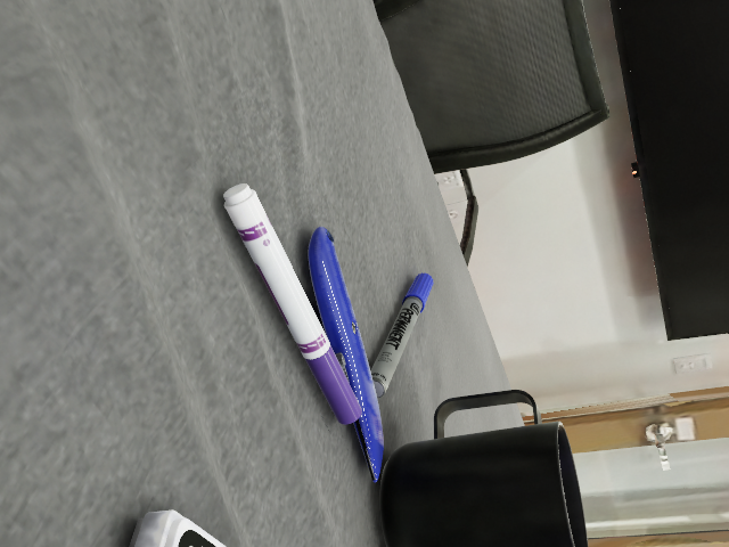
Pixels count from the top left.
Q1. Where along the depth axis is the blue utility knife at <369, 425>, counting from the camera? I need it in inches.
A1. around 14.4 inches

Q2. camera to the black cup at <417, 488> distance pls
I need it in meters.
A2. around 0.369 meters

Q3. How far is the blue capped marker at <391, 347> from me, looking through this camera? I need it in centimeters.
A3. around 42.9 centimeters

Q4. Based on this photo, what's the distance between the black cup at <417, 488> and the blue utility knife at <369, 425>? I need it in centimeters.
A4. around 4.4 centimeters

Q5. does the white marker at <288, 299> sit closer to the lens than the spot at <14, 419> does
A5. no

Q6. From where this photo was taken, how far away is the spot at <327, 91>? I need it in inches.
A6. around 17.5 inches

